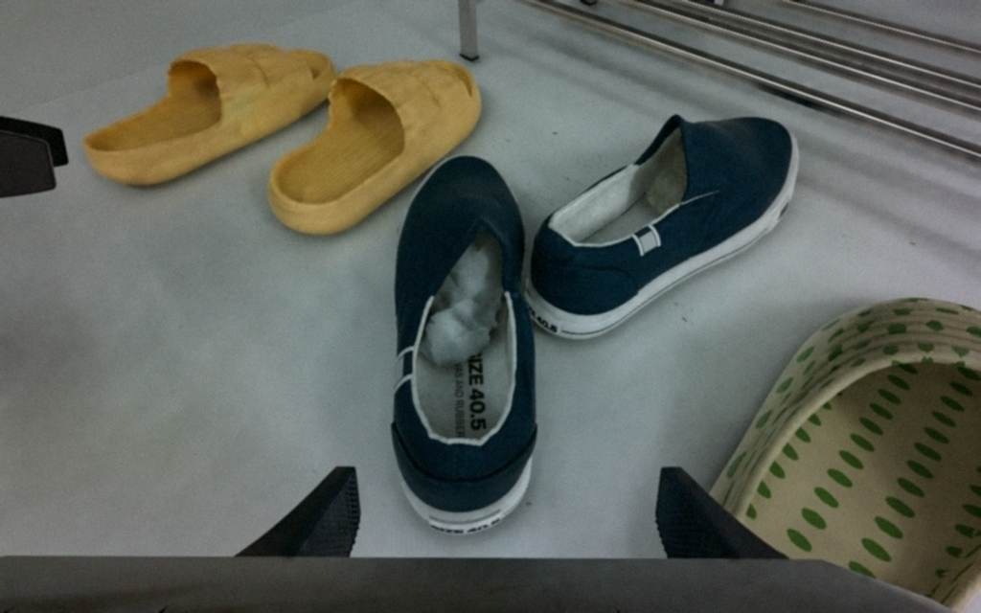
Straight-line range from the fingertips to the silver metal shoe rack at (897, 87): 16 inches.
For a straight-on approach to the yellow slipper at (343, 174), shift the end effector 5 inches left and 3 inches up.
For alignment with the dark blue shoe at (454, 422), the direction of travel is left.
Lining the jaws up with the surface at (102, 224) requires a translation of 13 inches left and 2 inches up.
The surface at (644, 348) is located 7 inches from the end effector's fingertips.
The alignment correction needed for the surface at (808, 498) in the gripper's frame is 6 inches right and 2 inches down.
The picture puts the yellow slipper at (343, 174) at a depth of 15 inches.
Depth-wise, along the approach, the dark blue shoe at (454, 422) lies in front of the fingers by 3 inches.
